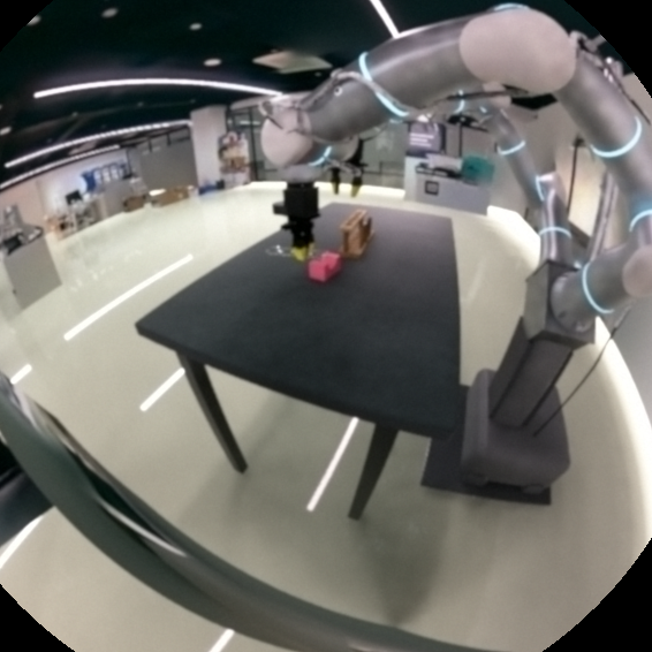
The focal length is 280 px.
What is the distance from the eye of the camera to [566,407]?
1.15m

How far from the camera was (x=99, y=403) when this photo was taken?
116.7 cm

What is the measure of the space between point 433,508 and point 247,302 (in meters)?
0.98

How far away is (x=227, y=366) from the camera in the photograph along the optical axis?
44.3 cm

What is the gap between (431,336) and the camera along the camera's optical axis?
0.49 meters

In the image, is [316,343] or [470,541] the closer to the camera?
[316,343]

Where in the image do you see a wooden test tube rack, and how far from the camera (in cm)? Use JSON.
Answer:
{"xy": [361, 241], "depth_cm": 78.2}

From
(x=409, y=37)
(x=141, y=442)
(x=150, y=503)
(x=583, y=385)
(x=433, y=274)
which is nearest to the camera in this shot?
(x=409, y=37)

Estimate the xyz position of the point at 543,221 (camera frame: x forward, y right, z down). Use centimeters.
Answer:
(70.7, 74.2, -34.2)

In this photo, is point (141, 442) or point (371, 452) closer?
point (371, 452)

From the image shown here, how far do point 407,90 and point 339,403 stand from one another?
414mm

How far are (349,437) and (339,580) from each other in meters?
0.60

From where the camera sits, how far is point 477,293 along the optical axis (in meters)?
2.14

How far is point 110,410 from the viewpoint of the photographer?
1.14 meters

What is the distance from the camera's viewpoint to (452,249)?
862mm

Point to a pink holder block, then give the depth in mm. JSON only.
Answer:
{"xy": [324, 270], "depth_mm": 645}

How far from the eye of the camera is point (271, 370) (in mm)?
425

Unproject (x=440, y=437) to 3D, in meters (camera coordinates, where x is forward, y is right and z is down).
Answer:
(0.348, 0.160, 0.154)

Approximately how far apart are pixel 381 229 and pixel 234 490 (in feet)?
3.76
